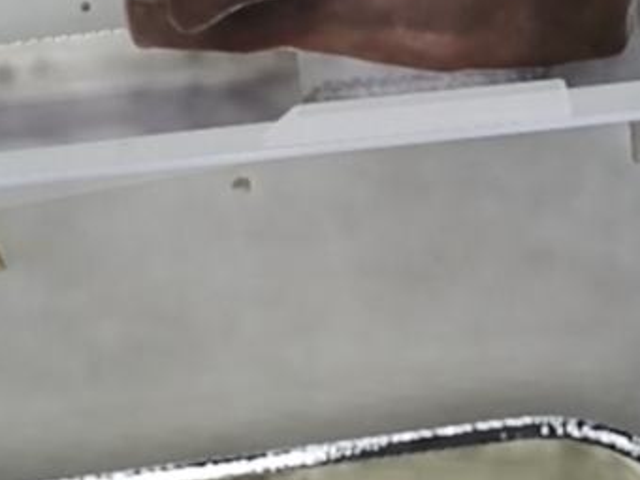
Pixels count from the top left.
[request] How much larger is the depth of the surface at (204, 456) than that of the brown meat patty seen at (516, 19)? Answer in a sentence.
[reply] Measured from the camera, the surface at (204, 456) sits behind the brown meat patty seen at (516, 19) by 8 cm.
[request] What's the length of the vector from the surface at (112, 68) to the surface at (383, 31)? Answer in a sentence.
[reply] distance from the surface at (112, 68) to the surface at (383, 31) is roughly 8 cm
[request] Estimate depth: the surface at (383, 31). Answer in a sentence.
[reply] The camera is separated from the surface at (383, 31) by 16 cm.
[request] What distance is there between the brown meat patty seen at (516, 19) and the surface at (409, 465)? Answer in a sentence.
[reply] The brown meat patty seen at (516, 19) and the surface at (409, 465) are 10 cm apart.
[request] Estimate the real-world distance between the surface at (366, 443) and the surface at (441, 386). Answer in a sentence.
[reply] As the crow flies, the surface at (366, 443) to the surface at (441, 386) is 3 cm.
[request] Where along the depth axis is the surface at (366, 443), counting from the camera? Answer in a sentence.
[reply] The camera is separated from the surface at (366, 443) by 21 cm.
[request] Find the distance between the surface at (317, 281) and the surface at (204, 456). Answer in a sentence.
[reply] In the real scene, the surface at (317, 281) and the surface at (204, 456) are separated by 4 cm, point to point.
[request] What's the depth of the surface at (441, 386) in this frame? Answer in a sentence.
[reply] The camera is separated from the surface at (441, 386) by 23 cm.
